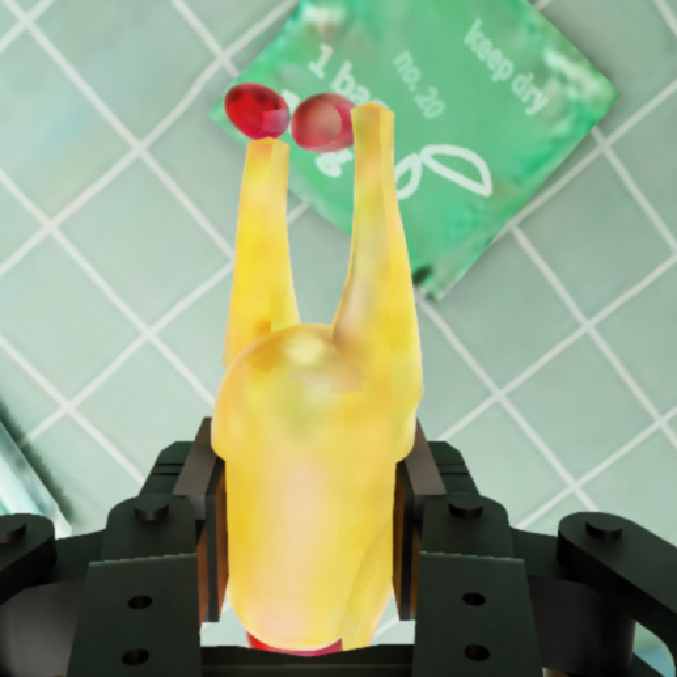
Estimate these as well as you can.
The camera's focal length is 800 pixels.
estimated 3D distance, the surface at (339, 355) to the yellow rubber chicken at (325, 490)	22 mm
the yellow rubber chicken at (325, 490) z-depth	127 mm
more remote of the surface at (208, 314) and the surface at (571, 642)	the surface at (208, 314)
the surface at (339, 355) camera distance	132 mm
